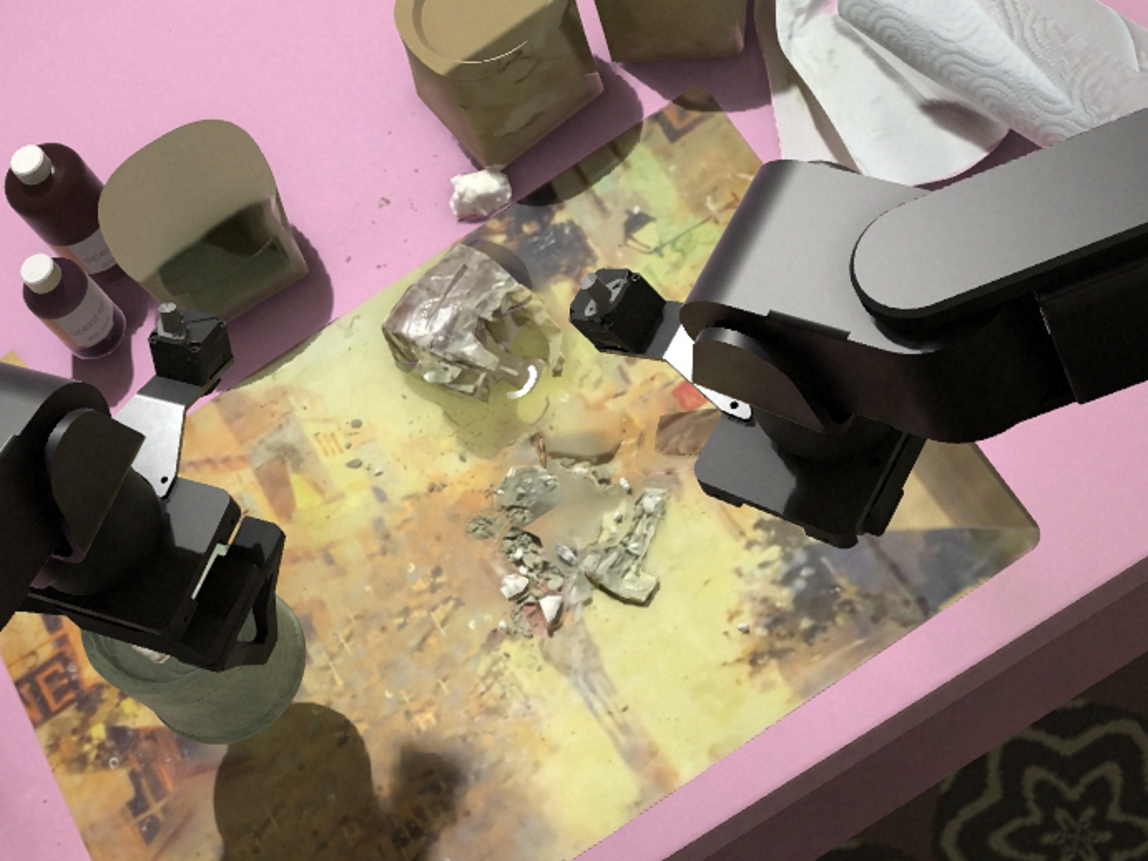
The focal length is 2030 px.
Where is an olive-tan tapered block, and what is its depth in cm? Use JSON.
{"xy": [499, 2], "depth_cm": 109.2}
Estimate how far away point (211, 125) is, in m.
1.111
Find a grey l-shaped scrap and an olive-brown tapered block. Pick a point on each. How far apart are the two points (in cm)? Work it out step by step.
Grey l-shaped scrap: pixel (613, 570), depth ≈ 100.4 cm
Olive-brown tapered block: pixel (195, 251), depth ≈ 107.6 cm
Gap in the image plane ≈ 27.7 cm
Depth gap = 107.6 − 100.4 = 7.2 cm
Straight-line distance = √(gap in the image plane² + depth gap²) = √(27.7² + 7.2²) = 28.6 cm
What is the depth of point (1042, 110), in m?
1.005
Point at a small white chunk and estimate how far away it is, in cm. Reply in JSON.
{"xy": [479, 195], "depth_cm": 111.0}
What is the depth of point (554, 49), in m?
1.080
